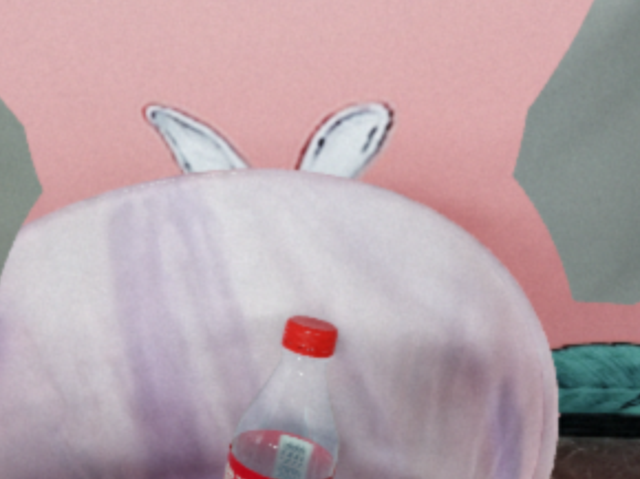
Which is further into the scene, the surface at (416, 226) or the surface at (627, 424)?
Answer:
Probably the surface at (627, 424).
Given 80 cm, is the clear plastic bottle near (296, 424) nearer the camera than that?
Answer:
yep
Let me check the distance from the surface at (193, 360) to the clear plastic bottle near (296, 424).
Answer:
The distance is about 8.8 cm.
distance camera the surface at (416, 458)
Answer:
It's 34.0 cm away.
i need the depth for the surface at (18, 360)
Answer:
That's 29.7 cm.
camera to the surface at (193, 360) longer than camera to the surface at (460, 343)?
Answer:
yep
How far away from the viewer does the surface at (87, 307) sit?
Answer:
32.2 cm.
